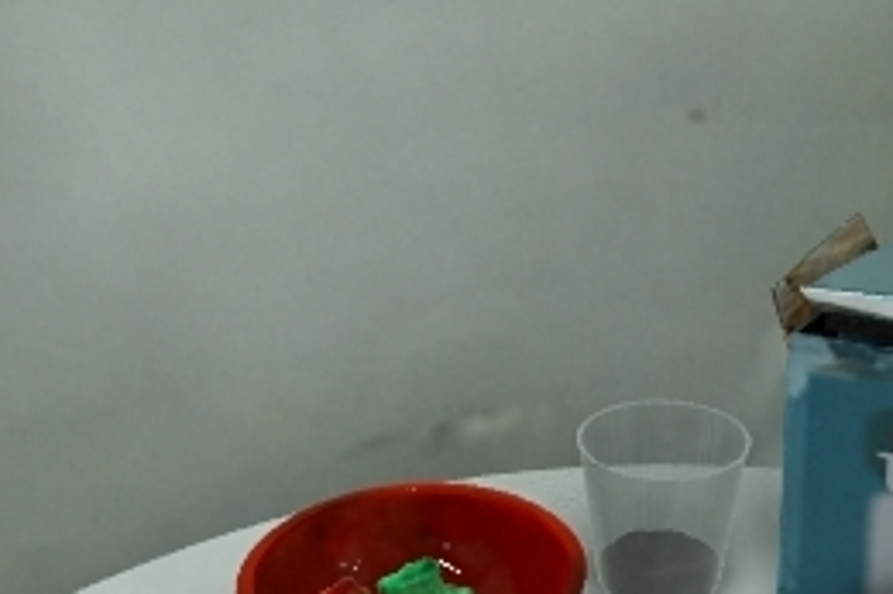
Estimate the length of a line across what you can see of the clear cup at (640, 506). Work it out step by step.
True size ≈ 7.4 cm
Endpoints: (587, 506), (735, 506)
Size in pixels = 735 − 587 = 148 px
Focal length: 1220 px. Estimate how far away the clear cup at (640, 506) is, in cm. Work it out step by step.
Depth = focal length × true size ÷ size in pixels = 1220 × 7.4 ÷ 148 = 61.0 cm
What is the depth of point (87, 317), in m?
0.827
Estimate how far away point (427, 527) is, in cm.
64.6
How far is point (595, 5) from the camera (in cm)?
88.1
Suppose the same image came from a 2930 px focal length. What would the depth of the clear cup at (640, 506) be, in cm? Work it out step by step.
Depth = focal length × true size ÷ size in pixels = 2930 × 7.4 ÷ 148 = 146.5 cm
